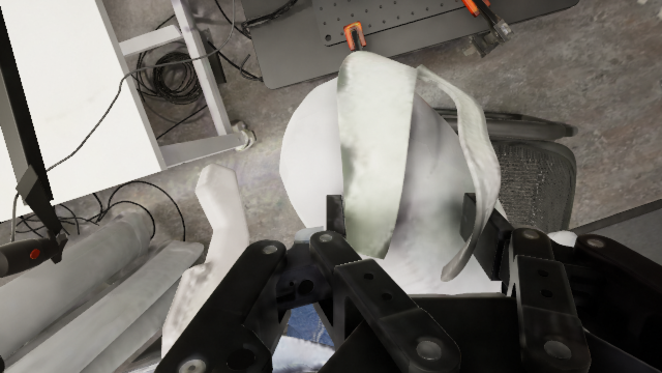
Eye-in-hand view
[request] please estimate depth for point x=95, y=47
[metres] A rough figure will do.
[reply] Measured from the camera, point x=95, y=47 is 0.74 m away.
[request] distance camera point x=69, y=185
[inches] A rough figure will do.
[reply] In this image, the depth of point x=69, y=185 is roughly 32 in.
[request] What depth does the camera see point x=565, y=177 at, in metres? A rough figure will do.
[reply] The camera is separated from point x=565, y=177 by 1.00 m.
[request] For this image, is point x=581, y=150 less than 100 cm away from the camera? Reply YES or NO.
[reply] NO.
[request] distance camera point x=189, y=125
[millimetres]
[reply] Point x=189, y=125 sits 1510 mm from the camera.
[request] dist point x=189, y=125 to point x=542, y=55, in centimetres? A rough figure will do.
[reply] Going straight from point x=189, y=125 to point x=542, y=55 covers 134 cm.
